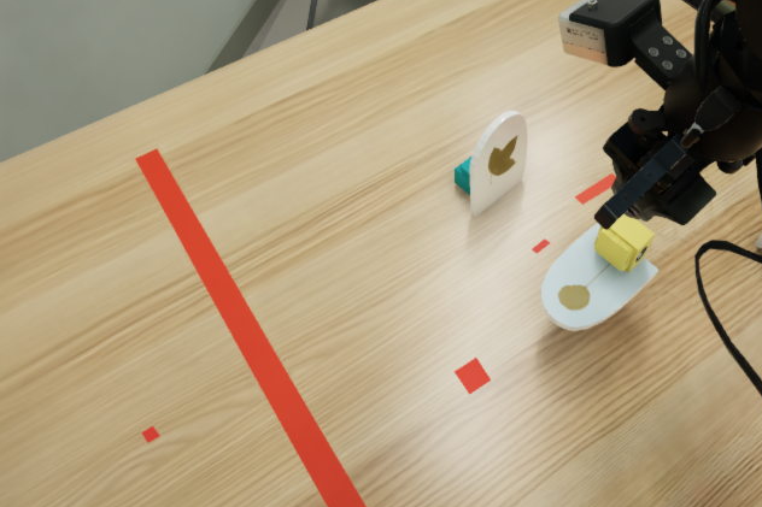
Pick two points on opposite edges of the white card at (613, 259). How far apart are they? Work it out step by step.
Actual size ≈ 9.2 cm
Edge pixels: (549, 318), (648, 228)
Apparent size = √((648 − 549)² + (318 − 228)²) = 134 px
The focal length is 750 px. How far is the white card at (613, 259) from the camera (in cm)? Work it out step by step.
Depth = focal length × actual size / apparent size = 750 × 9.2 / 134 = 51.5 cm
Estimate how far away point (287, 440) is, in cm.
49.8
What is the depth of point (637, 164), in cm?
39.6
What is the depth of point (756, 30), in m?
0.316
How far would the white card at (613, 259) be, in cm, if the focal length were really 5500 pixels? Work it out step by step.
Depth = focal length × actual size / apparent size = 5500 × 9.2 / 134 = 377.6 cm
